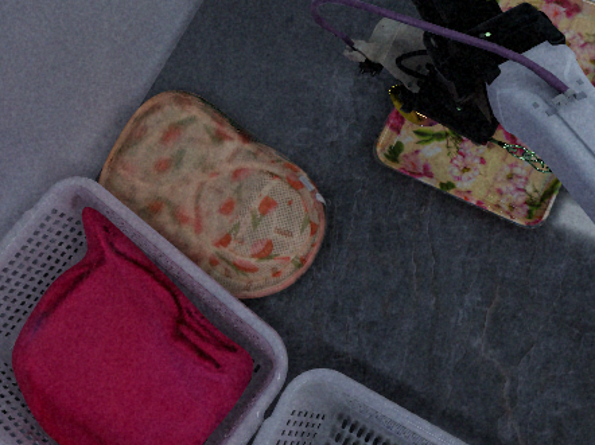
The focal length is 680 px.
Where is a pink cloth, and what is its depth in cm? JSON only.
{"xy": [115, 308], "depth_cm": 75.1}
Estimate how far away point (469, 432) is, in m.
0.728
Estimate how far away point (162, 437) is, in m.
0.706
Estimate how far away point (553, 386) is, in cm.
73.0
